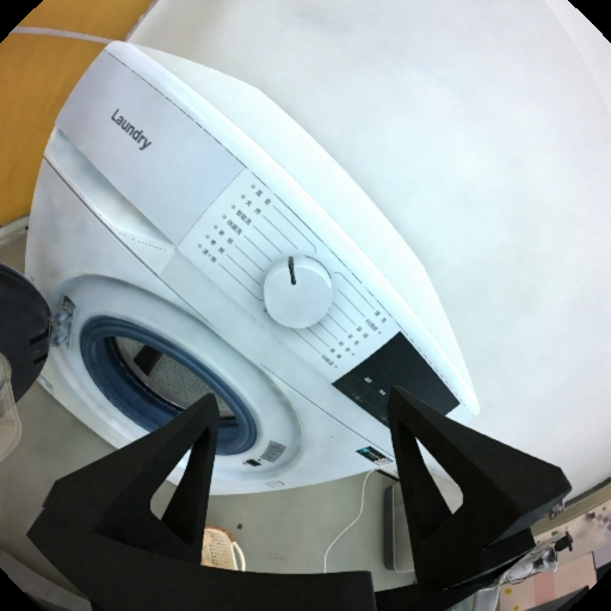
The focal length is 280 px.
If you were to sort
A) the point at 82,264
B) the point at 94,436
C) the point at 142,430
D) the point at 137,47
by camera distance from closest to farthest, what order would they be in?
the point at 137,47 → the point at 82,264 → the point at 142,430 → the point at 94,436

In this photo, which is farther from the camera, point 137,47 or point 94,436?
point 94,436

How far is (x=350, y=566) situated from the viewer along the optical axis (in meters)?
0.867

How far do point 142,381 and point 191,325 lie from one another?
36.7cm

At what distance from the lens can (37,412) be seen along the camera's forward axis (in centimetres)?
47.0

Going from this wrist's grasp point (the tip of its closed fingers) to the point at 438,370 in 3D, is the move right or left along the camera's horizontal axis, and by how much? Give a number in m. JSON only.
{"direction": "right", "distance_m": 0.144}

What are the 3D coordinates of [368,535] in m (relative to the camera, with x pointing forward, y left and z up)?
(1.061, -0.323, -1.186)

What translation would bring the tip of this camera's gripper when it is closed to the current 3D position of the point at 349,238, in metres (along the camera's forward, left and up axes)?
(0.122, -0.039, 0.099)

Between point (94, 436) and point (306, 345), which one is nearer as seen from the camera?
point (306, 345)

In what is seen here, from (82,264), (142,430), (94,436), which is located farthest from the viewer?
(94,436)

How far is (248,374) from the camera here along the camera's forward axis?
29.7cm

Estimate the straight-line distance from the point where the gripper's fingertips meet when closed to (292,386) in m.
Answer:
0.173

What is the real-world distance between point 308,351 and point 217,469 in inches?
17.47

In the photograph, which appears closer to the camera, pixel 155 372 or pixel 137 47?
pixel 137 47

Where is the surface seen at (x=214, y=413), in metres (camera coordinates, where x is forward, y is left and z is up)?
(0.105, 0.038, -0.045)

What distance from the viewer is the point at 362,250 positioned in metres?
0.242

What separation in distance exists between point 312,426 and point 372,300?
0.179 m

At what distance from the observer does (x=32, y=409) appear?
1.513 feet

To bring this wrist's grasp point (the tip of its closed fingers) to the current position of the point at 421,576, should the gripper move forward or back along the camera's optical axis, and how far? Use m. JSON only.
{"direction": "back", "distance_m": 0.054}

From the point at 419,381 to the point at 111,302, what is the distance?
36.2 cm

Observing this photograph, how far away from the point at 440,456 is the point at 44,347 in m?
0.473

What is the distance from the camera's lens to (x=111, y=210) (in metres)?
0.206

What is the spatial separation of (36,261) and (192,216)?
0.269m

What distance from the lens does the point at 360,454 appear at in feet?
1.121

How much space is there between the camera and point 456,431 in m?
0.064

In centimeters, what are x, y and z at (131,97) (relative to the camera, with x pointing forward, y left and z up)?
(15.0, 14.3, 17.1)

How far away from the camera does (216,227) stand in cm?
20.2
